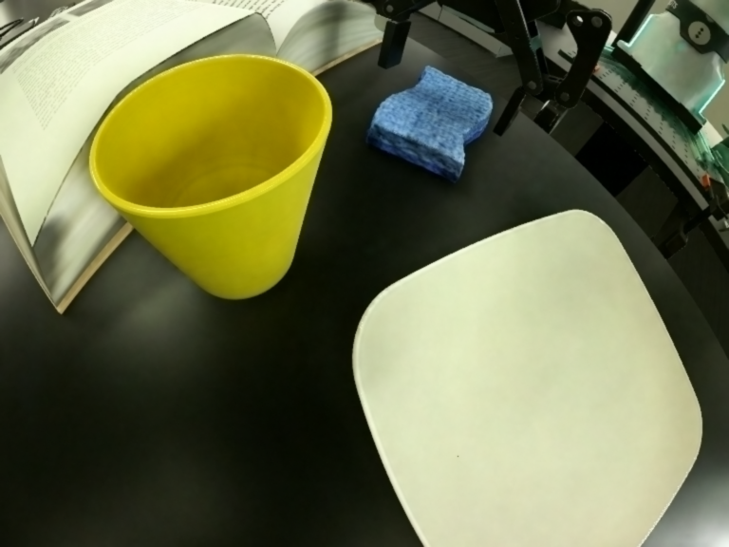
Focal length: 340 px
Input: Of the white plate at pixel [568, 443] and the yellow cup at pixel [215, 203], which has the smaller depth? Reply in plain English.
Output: In the depth comparison of the white plate at pixel [568, 443] and the yellow cup at pixel [215, 203], the closer one is the yellow cup.
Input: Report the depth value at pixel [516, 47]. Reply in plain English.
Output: Relative to the camera, pixel [516, 47] sits at a depth of 13.6 cm.
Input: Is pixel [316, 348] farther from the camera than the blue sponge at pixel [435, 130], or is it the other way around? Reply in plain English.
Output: Looking at pixel [316, 348] and the blue sponge at pixel [435, 130], the one further back is the blue sponge at pixel [435, 130].
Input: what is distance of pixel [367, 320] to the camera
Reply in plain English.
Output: Measured from the camera, pixel [367, 320] is 13.3 cm away.
